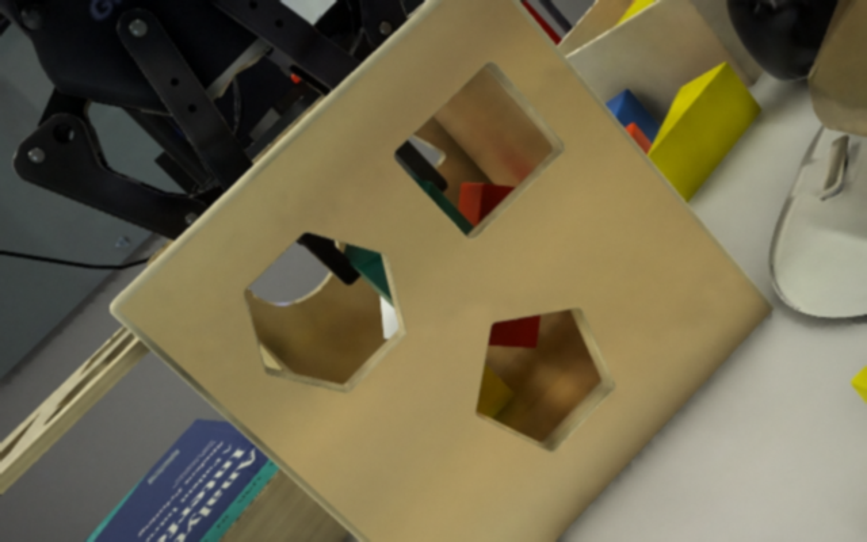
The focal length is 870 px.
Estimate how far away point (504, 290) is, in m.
0.25
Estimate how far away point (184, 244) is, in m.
0.23
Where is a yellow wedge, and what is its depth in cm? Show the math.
Pixel: (687, 161)
Opposite edges: (672, 104), (729, 151)
Span in pixels = sqrt((729 - 672)^2 + (151 - 104)^2) = 74 px
True span ≈ 3.4 cm
Distance = focal length * true span / span in pixels = 870 * 3.4 / 74 = 40.0 cm
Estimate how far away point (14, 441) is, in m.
0.31
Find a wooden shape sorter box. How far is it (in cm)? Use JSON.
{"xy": [453, 73], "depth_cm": 24.0}
